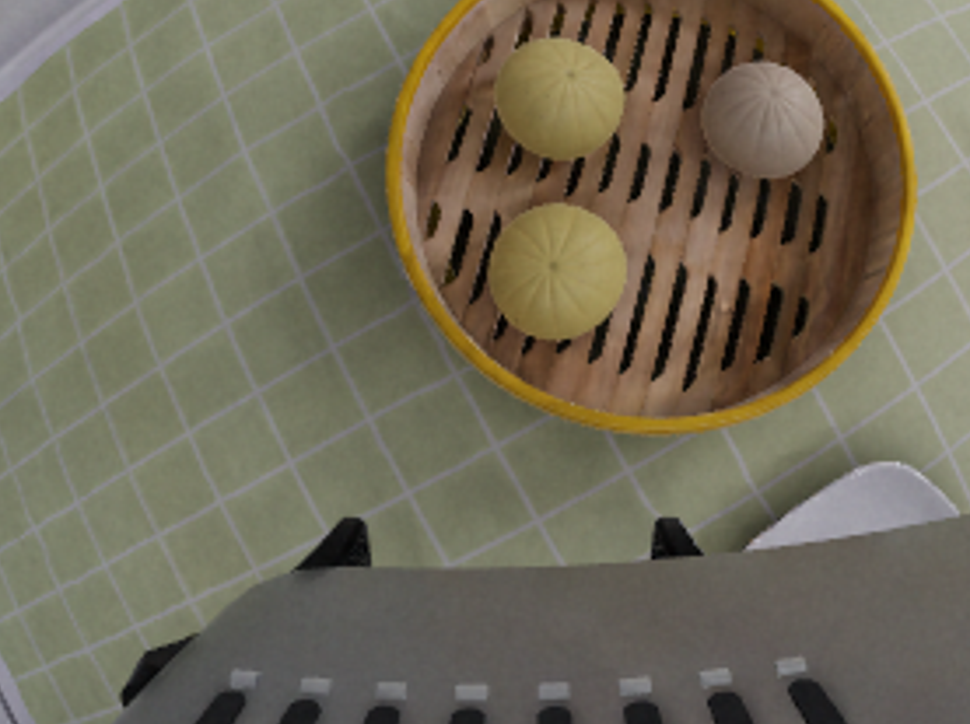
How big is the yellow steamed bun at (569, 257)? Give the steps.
Real size ≈ 5.3 cm
Endpoints: (508, 319), (605, 222)
Size in pixels = √((605 - 508)² + (319 - 222)²) = 137 px
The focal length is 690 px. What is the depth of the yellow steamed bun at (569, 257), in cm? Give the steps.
Distance = focal length × real size / size in pixels = 690 × 5.3 / 137 = 26.7 cm
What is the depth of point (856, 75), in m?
0.28
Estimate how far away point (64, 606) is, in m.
0.30
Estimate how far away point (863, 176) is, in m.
0.29
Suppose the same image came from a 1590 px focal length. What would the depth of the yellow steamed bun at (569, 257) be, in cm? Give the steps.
Distance = focal length × real size / size in pixels = 1590 × 5.3 / 137 = 61.5 cm
